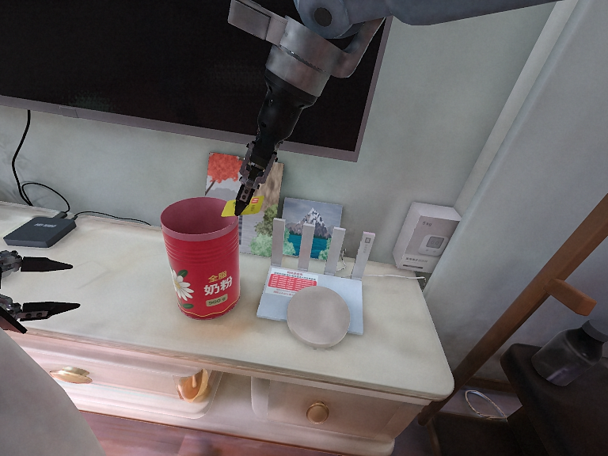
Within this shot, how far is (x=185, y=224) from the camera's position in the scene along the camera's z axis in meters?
0.517

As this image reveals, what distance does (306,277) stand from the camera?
61.6 centimetres

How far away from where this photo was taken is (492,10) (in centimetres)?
20.3

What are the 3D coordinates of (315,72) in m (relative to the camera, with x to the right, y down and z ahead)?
(0.013, -0.173, 0.288)

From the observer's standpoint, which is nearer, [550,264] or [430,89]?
[550,264]

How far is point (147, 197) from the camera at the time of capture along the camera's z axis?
2.524 feet

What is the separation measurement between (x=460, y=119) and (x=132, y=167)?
0.841 meters

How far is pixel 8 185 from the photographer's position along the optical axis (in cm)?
79.2

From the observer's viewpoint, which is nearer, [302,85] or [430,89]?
[302,85]

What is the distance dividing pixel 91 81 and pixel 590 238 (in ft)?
3.112

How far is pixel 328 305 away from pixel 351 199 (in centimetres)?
30.3

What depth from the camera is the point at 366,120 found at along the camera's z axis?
501mm

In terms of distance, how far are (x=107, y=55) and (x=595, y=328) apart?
3.301 ft

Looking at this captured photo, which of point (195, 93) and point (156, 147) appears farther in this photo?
point (156, 147)

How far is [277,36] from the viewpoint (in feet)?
0.922

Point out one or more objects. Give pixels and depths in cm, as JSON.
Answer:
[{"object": "white small box", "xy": [418, 234], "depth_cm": 66.3}, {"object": "cabinet drawer", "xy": [281, 403], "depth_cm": 61.5}, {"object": "red milk tin", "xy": [210, 235], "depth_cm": 41.7}, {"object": "dark bottle", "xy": [567, 359], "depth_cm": 47.6}, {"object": "white router", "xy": [278, 277], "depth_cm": 60.7}, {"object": "small black box", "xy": [36, 236], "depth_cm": 63.3}]

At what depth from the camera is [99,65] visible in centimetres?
49.9

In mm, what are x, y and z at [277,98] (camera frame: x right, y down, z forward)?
(-32, -155, 311)
